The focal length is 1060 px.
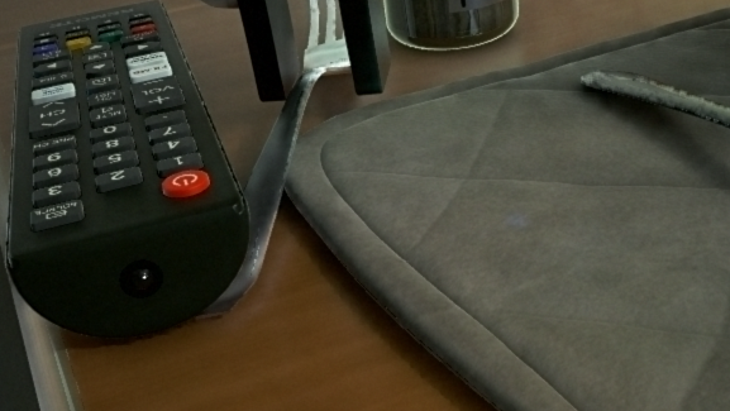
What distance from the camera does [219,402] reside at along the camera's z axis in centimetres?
18.1

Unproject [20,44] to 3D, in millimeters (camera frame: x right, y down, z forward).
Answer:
(-99, -46, 312)

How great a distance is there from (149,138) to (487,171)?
0.07 metres

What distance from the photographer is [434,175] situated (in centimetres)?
23.5

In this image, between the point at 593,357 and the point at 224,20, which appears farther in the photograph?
the point at 224,20

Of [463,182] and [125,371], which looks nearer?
[125,371]

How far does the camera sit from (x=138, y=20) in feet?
1.02

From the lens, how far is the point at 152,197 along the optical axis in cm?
20.2

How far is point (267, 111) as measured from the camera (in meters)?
0.30

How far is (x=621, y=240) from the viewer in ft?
0.65

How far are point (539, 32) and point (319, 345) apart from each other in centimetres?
17.5

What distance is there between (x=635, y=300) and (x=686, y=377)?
2.2 cm

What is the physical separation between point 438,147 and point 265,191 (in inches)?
1.63

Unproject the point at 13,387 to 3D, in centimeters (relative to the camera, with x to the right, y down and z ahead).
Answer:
(-18.6, 9.7, 57.8)

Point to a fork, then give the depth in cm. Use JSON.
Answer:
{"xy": [262, 186], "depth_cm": 24.0}

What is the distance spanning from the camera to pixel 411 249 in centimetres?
20.7

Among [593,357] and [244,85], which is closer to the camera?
[593,357]

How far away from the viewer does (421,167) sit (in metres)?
0.24
